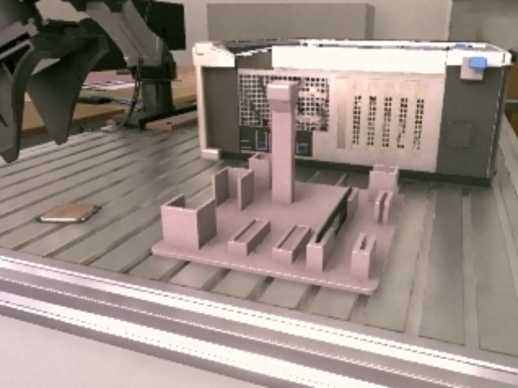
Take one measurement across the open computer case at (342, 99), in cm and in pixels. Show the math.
Physical size ≈ 41.8 cm
Endpoints: (195, 84), (503, 117)
Apparent size = sqrt((503 - 195)^2 + (117 - 84)^2) = 310 px
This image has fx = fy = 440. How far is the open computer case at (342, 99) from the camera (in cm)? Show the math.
Depth = focal length * physical size / apparent size = 440 * 41.8 / 310 = 59.3 cm
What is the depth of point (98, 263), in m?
0.388
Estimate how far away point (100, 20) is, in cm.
69.6
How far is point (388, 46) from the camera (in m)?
0.958
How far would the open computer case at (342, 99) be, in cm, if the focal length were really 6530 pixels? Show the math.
Depth = focal length * physical size / apparent size = 6530 * 41.8 / 310 = 880.5 cm
